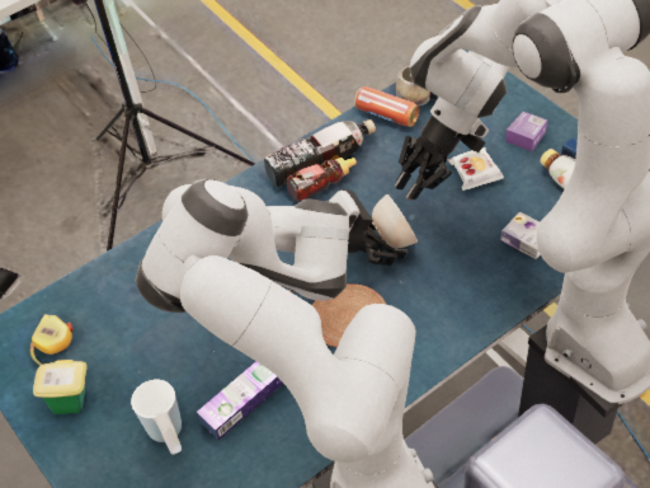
### how about the toothpaste box seen at (218, 408), is it farther than 8 feet from the camera
No

### What's the range from the camera to point (499, 442)? Tell me briefly.
6 feet or so.

### How far away from the viewer does the yellow tape measure seen at (45, 336) sit? Answer in a sentence.
I'd estimate 6 feet.

### distance camera the red can seen at (409, 116)
Tell me briefly.
Approximately 7 feet.

### Depth estimate for the green container seen at (51, 384), please. Tell me briefly.
About 6 feet from the camera.

### I'm trying to figure out if the soy sauce bottle seen at (330, 139) or point (590, 150) is closer to the camera. Which? Answer in a sentence.
Point (590, 150) is closest.

### Does point (571, 385) appear deeper in the image than point (536, 186)?
No

